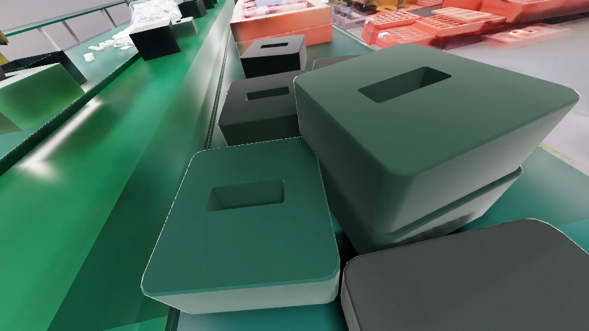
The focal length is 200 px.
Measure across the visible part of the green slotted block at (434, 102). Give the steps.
Actual size ≈ 11.3 cm
Endpoints: (404, 43), (478, 189)
Size in the image = √((478 − 404)² + (189 − 43)²) = 164 px
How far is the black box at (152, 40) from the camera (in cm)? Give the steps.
Actual size ≈ 13.7 cm
Endpoints: (135, 45), (177, 34)
Size in the image = √((177 − 135)² + (45 − 34)²) = 43 px
Depth = focal length × actual size / size in the image = 200 × 13.7 / 43 = 63.7 cm
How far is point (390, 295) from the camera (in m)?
0.088
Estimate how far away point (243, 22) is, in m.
0.447
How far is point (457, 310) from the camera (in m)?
0.081
